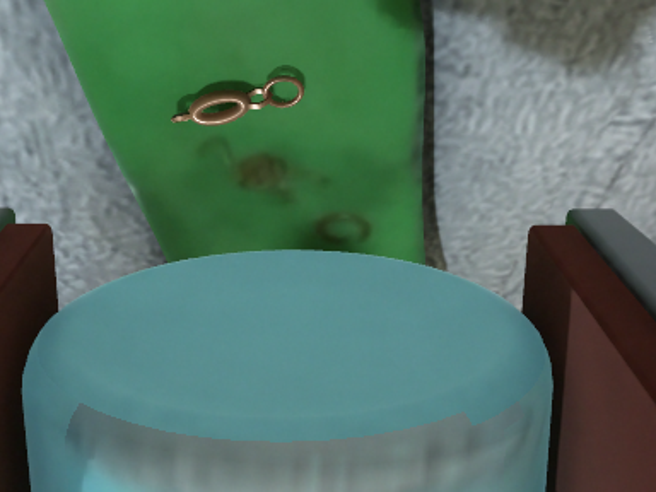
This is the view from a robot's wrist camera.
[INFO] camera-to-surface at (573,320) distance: 6.2 cm.
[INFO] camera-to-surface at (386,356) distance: 6.5 cm.
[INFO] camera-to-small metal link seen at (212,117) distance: 11.6 cm.
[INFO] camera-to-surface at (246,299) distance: 7.5 cm.
